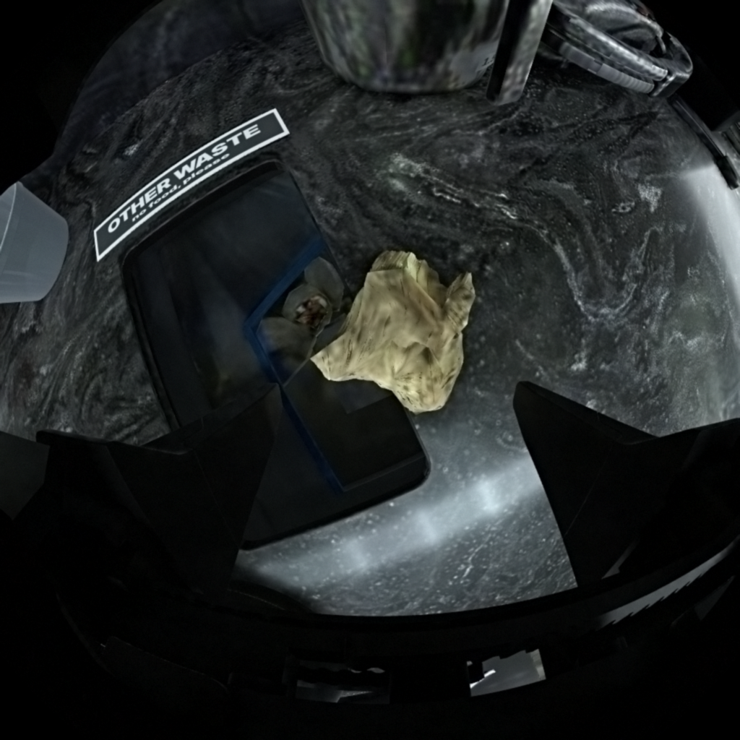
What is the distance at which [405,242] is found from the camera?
0.579 feet

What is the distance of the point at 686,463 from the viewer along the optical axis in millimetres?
38

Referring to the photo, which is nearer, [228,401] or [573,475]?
[573,475]

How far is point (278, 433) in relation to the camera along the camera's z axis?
43.8 cm

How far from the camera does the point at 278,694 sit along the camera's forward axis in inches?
0.85

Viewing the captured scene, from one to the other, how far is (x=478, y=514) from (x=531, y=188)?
0.707 feet

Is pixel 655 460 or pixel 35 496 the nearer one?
pixel 35 496

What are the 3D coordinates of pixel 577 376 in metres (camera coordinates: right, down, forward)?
(0.131, 0.004, 0.174)

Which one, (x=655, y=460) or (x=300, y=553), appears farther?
(x=300, y=553)

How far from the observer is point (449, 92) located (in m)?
0.170

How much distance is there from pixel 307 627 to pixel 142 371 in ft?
0.687

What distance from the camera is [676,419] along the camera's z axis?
0.561 feet

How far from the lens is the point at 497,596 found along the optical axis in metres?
0.176

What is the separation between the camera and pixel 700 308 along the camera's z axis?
169 mm

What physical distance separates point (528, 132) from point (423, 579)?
32.5 centimetres

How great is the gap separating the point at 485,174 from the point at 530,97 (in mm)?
111

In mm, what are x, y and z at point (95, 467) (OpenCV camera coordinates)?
(-48, 17, 40)
